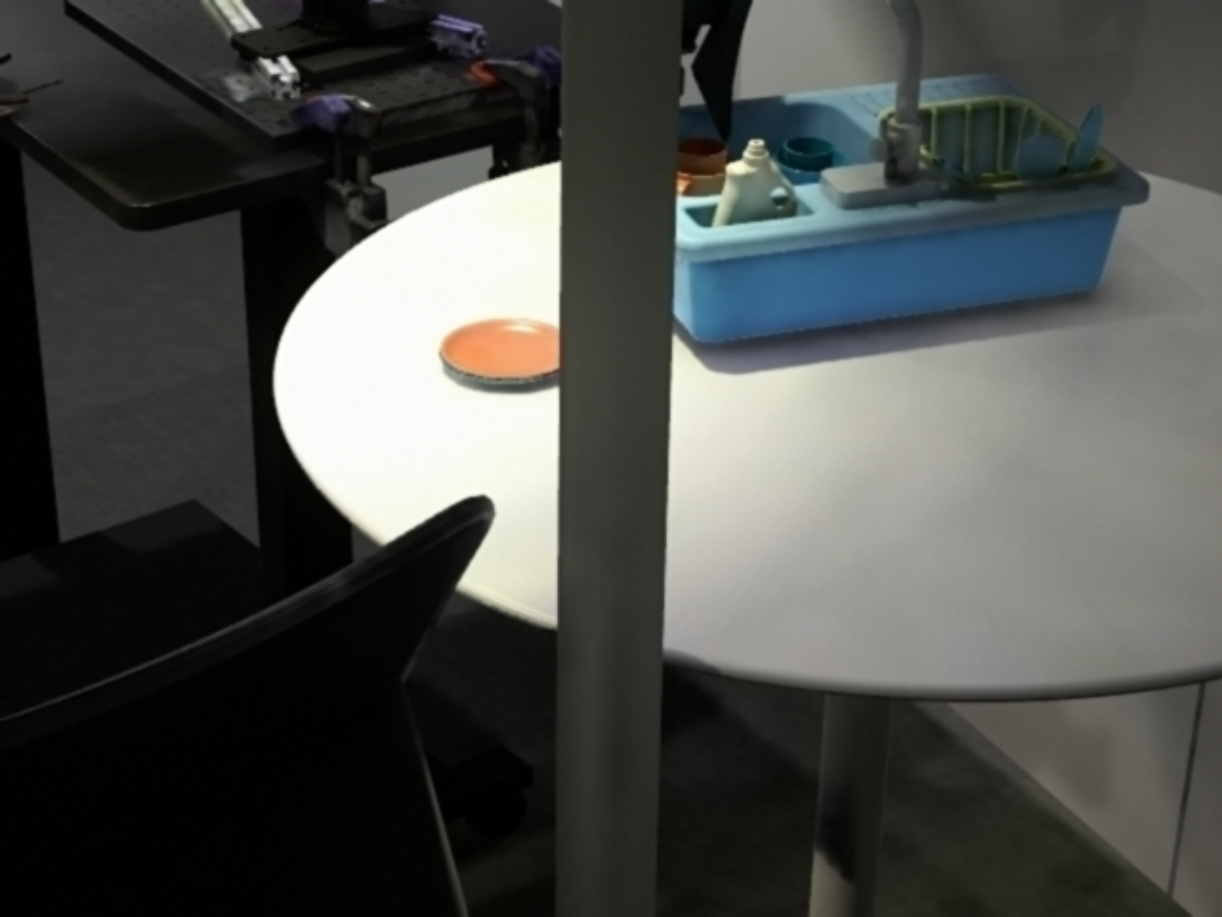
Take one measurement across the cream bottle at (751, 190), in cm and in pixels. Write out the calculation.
Real span ~ 5.3 cm
Opposite edges: (721, 194), (791, 186)
Apparent span = sqrt((791 - 721)**2 + (194 - 186)**2) = 70 px
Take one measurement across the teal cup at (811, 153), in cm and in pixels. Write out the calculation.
Real span ~ 3.9 cm
Opposite edges: (785, 153), (834, 153)
Apparent span = 834 - 785 = 49 px
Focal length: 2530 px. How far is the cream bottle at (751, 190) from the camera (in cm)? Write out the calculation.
Distance = focal length * real span / apparent span = 2530 * 5.3 / 70 = 191.6 cm
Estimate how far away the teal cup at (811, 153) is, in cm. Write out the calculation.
Distance = focal length * real span / apparent span = 2530 * 3.9 / 49 = 201.4 cm
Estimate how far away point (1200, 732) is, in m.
2.926
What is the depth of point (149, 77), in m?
2.423
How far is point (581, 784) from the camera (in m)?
0.839
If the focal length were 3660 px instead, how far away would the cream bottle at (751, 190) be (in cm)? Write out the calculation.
Distance = focal length * real span / apparent span = 3660 * 5.3 / 70 = 277.1 cm
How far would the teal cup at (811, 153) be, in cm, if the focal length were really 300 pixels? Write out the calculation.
Distance = focal length * real span / apparent span = 300 * 3.9 / 49 = 23.9 cm
